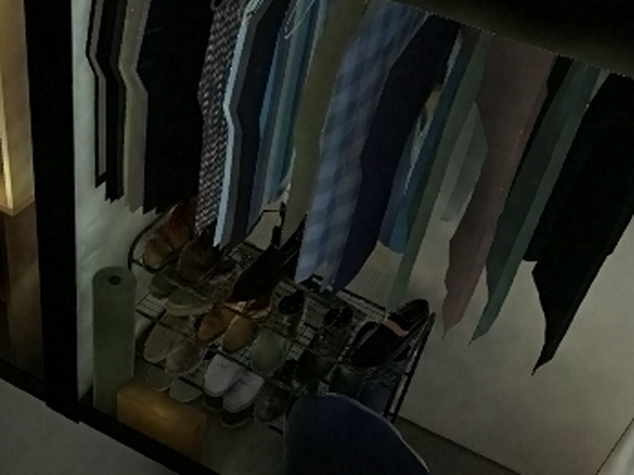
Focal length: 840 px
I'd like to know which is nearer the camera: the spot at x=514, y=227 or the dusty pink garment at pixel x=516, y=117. The dusty pink garment at pixel x=516, y=117.
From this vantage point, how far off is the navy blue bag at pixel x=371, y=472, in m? 2.3 metres.
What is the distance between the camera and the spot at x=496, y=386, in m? 2.7 metres.
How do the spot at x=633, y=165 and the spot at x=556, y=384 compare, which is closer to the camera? The spot at x=633, y=165.
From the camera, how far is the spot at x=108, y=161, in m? 2.1 metres.
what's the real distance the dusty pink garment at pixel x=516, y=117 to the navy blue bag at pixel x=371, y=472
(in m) 1.1 metres.
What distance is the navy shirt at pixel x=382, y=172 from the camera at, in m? 1.9 metres.
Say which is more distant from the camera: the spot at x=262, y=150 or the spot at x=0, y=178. The spot at x=0, y=178.
